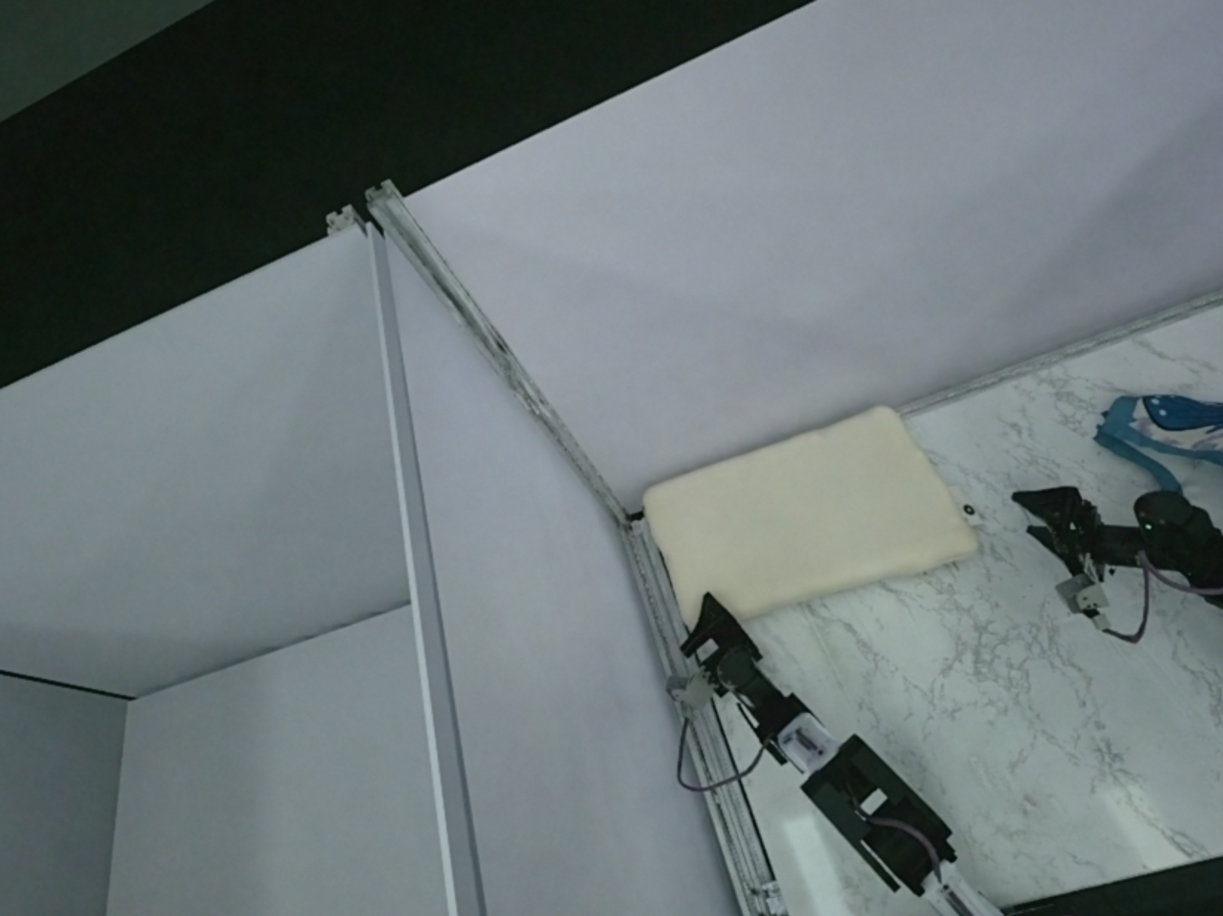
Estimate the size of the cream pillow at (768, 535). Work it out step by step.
Real span ≈ 47.8 cm
Endpoints: (668, 571), (939, 475)
Apparent span = sqrt((939 - 668)^2 + (571 - 475)^2) = 288 px
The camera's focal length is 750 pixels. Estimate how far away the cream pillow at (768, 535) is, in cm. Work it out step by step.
Distance = focal length * real span / apparent span = 750 * 47.8 / 288 = 124.5 cm
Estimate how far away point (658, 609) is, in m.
1.417
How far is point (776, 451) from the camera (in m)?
1.374
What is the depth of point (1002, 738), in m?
1.104
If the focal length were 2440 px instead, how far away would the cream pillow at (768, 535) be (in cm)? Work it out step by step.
Distance = focal length * real span / apparent span = 2440 * 47.8 / 288 = 405.0 cm
